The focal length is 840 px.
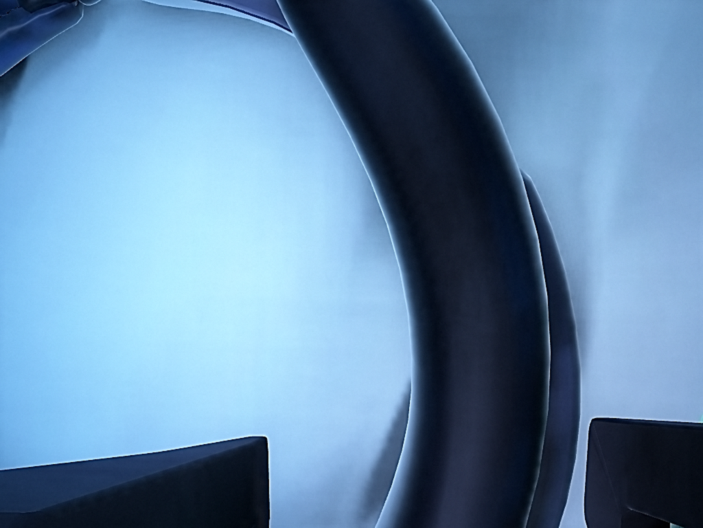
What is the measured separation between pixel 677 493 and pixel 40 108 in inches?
4.97

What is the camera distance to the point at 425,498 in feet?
0.37

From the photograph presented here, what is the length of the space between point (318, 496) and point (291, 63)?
87 millimetres

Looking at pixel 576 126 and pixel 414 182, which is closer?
pixel 414 182

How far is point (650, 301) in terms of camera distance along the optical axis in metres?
0.16

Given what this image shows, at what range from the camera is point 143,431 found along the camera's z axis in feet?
0.55

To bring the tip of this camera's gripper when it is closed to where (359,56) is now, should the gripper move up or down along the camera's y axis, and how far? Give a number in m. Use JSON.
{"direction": "up", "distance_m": 0.054}

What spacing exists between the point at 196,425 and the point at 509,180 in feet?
0.31

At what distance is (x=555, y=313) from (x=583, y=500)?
0.192ft

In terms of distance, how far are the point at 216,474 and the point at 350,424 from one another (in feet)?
0.31

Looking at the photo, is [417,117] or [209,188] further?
[209,188]

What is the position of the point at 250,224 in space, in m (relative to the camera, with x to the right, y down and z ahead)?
(-0.019, -0.008, 0.160)

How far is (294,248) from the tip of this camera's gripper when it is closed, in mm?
61

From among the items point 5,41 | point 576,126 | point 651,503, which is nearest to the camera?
point 651,503

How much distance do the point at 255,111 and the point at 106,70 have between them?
2.8 centimetres

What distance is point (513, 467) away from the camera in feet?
0.36

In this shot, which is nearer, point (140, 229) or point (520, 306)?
point (520, 306)

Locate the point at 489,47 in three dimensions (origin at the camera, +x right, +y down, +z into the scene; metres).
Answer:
(0.025, -0.039, 0.152)

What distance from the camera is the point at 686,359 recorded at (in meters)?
0.17

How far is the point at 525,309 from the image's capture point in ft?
0.34

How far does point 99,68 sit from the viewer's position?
0.15m

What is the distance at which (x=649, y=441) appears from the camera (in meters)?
0.09

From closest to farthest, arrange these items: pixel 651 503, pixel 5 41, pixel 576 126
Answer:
pixel 651 503 < pixel 5 41 < pixel 576 126

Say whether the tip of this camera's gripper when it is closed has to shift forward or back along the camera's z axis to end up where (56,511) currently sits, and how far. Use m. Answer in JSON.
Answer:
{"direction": "back", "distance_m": 0.072}

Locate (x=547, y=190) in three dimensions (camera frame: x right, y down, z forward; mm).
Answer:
(37, -14, 158)

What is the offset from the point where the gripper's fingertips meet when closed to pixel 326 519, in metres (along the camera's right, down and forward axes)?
(-0.015, 0.024, 0.061)

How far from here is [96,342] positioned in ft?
0.54
